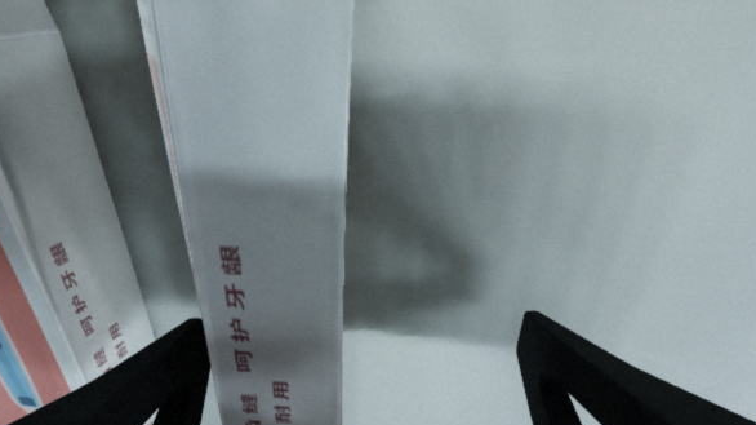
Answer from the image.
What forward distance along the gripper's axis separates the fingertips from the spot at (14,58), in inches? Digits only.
1.0
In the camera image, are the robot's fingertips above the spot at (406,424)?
yes
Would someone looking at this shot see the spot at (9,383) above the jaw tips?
no
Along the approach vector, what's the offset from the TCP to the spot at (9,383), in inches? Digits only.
0.6
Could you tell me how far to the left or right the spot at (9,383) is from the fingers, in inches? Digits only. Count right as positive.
-4.3
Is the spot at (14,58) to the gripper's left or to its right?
left
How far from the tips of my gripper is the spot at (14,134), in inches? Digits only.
3.7
